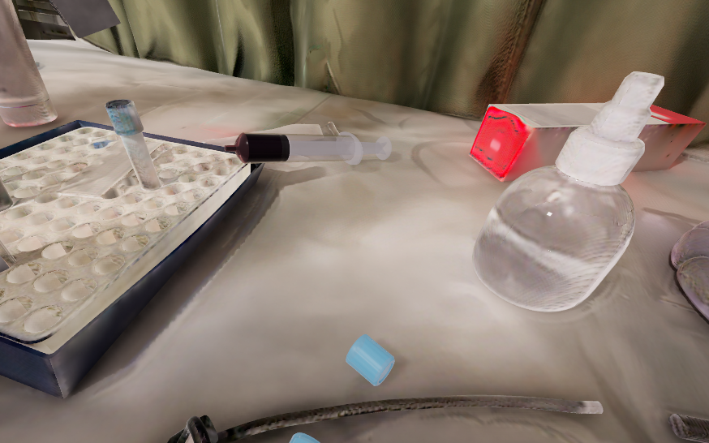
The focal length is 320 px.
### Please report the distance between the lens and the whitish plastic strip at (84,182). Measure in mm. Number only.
195

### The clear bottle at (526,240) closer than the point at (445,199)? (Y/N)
Y

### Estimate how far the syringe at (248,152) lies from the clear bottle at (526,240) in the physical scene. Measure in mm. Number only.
175

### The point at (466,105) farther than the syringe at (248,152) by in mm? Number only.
202

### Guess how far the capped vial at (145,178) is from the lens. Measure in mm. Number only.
194

